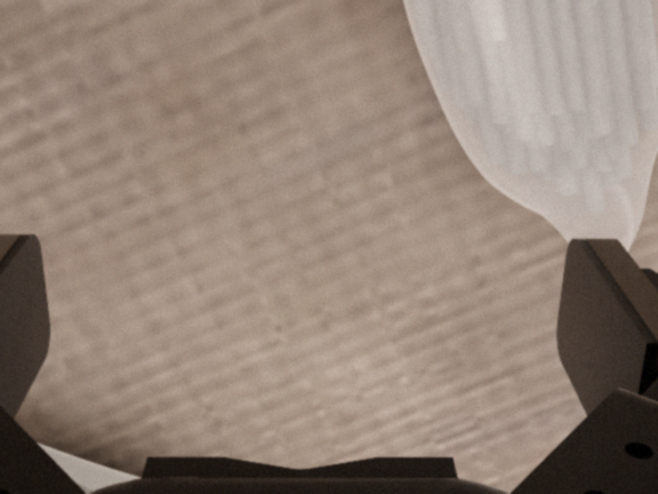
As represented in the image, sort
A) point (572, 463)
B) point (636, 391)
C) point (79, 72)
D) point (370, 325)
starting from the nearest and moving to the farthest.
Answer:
1. point (572, 463)
2. point (636, 391)
3. point (79, 72)
4. point (370, 325)

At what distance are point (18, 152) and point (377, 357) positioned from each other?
5.68 inches

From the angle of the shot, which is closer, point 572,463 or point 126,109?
point 572,463

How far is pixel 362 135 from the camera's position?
303 mm

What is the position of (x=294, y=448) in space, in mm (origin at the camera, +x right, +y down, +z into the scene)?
(-13, 77, 350)

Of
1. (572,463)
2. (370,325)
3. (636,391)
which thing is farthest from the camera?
(370,325)

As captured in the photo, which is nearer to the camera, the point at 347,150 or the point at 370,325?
the point at 347,150

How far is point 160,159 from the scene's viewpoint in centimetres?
30.4

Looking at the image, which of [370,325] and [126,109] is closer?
[126,109]

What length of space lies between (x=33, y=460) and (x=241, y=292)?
24.4cm

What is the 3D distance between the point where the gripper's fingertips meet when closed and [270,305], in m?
0.172

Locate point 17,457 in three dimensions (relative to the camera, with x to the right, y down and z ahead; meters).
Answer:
(-0.027, 0.019, 0.080)

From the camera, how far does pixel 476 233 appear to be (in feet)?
1.044

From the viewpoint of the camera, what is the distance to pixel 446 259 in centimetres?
32.2

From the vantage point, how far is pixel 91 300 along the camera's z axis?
323 millimetres

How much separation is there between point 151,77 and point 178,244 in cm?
5.8

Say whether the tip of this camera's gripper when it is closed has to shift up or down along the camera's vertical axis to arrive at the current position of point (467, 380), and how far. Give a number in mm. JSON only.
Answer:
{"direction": "down", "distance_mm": 45}

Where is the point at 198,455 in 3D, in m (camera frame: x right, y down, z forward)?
(-0.050, 0.080, 0.350)

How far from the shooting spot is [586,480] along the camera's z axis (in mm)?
78

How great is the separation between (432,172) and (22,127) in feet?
0.447

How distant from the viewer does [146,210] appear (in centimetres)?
31.1

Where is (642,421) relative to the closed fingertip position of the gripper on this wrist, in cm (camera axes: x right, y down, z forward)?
(3.4, 1.2, -6.9)

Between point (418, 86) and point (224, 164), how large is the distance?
0.069m

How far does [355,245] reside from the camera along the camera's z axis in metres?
0.318

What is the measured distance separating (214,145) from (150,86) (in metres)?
0.028

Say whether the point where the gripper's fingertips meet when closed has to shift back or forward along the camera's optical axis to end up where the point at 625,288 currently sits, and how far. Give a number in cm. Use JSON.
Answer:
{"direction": "back", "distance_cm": 2.9}

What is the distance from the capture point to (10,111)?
296 millimetres
